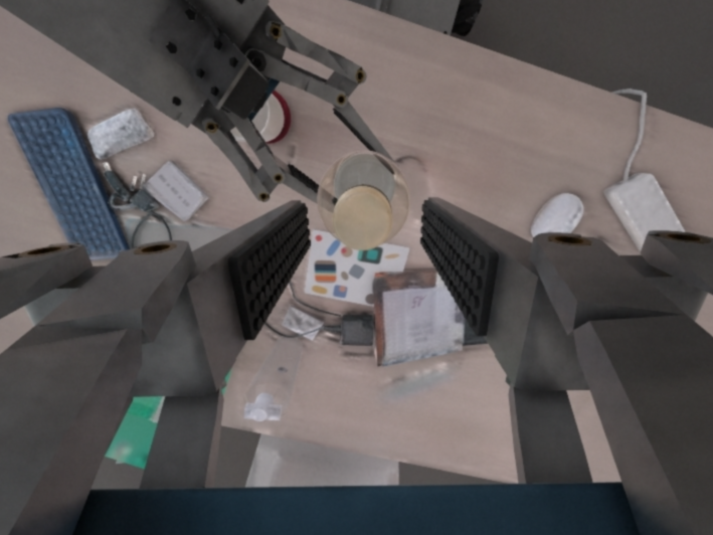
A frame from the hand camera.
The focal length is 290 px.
- Distance from the white power adapter at pixel (645, 207) to the spot at (643, 411) in cm? Round it. Format: JSON
- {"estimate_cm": 75}
- So how far away from us is the white power adapter at pixel (645, 207) in this picture in cm? Round it. Format: JSON
- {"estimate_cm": 54}
- farther from camera: the spot at (48, 113) than the spot at (24, 255)? Format: JSON
- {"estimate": true}
